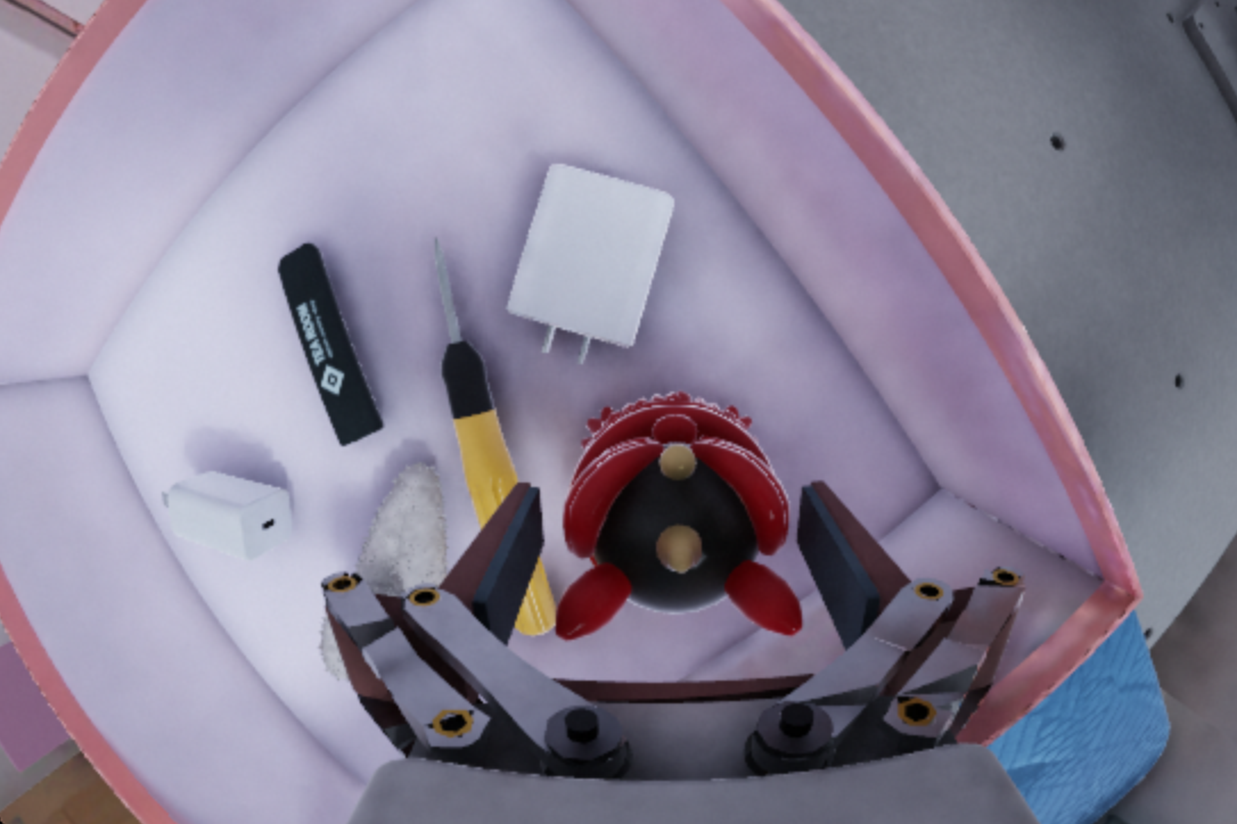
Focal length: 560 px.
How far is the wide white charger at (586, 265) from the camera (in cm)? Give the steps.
Actual size ~ 5.0 cm
Edge pixels: (568, 329), (613, 177)
Size in the image = sqrt((613 - 568)**2 + (329 - 177)**2) = 159 px
Distance = focal length * actual size / size in the image = 560 * 5.0 / 159 = 17.6 cm
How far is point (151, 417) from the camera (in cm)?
20.7
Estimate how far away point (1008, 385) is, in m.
0.104
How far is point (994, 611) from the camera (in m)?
0.082
